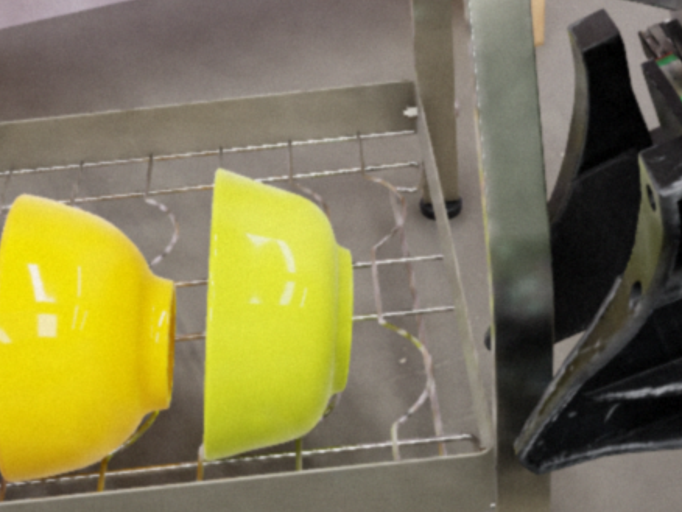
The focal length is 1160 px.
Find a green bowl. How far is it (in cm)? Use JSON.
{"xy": [298, 301], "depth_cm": 41.0}
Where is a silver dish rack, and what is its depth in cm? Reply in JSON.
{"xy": [506, 221], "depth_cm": 36.4}
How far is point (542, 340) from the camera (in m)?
0.380
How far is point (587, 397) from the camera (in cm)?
35.2
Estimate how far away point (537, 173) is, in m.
0.362
